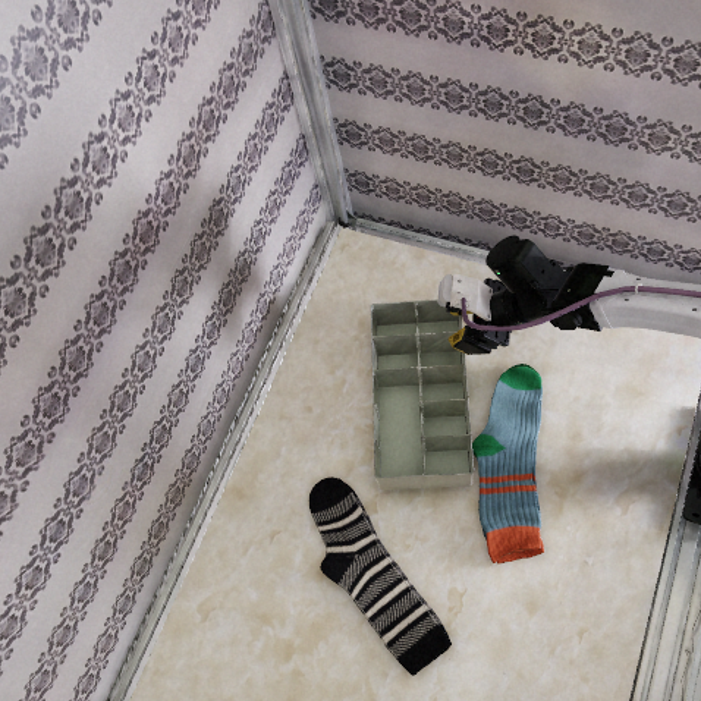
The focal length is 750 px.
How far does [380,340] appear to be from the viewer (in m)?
1.28

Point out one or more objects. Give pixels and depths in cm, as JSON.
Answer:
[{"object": "grey box", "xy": [405, 339], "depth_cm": 127.7}, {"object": "striped sock", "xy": [384, 606], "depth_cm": 114.9}, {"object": "blue sock", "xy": [502, 528], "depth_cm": 117.1}]

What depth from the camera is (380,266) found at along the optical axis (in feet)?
4.65

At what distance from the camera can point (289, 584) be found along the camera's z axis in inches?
46.83

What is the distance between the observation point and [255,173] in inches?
45.84

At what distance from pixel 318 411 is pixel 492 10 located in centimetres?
67.9

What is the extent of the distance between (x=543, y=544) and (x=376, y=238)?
0.64 meters

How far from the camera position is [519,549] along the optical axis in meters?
1.15

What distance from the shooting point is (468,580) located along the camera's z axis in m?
1.16

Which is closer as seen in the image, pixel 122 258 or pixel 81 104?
pixel 81 104

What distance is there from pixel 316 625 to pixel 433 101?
828 mm

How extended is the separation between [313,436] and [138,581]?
36.3 cm

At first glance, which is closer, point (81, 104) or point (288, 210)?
point (81, 104)

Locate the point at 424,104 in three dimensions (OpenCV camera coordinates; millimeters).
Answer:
(115, -379, 1171)

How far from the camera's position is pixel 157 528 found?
3.863 ft

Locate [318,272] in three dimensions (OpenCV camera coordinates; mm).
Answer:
(-60, -150, 1447)

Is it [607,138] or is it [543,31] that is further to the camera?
[607,138]

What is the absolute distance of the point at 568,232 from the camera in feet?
4.34
